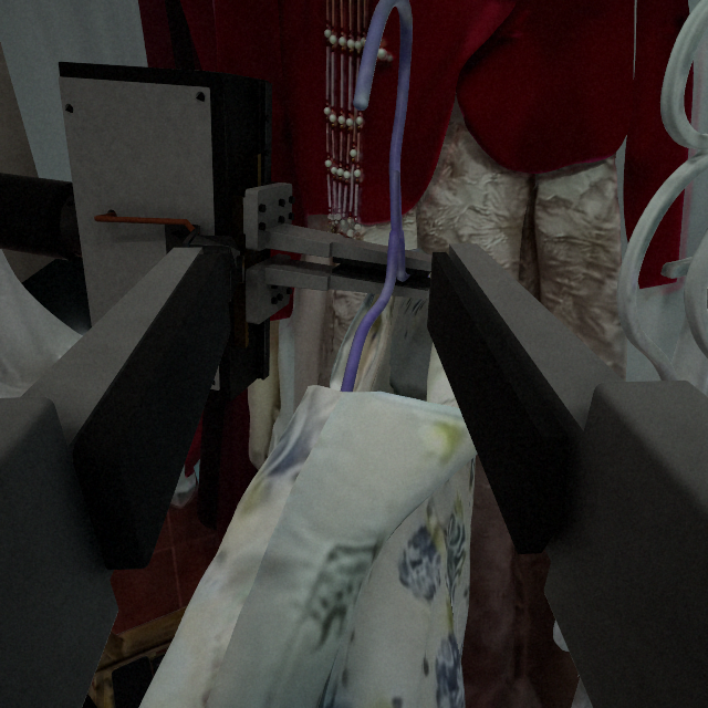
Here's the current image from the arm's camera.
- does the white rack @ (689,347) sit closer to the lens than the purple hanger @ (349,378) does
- No.
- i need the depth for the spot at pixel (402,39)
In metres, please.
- 0.190 metres.
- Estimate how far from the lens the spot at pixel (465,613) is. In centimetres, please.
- 31.1 centimetres.
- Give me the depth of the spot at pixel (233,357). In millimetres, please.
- 272 millimetres.
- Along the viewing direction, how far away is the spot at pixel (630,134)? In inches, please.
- 25.5 inches.
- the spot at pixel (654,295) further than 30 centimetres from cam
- Yes.
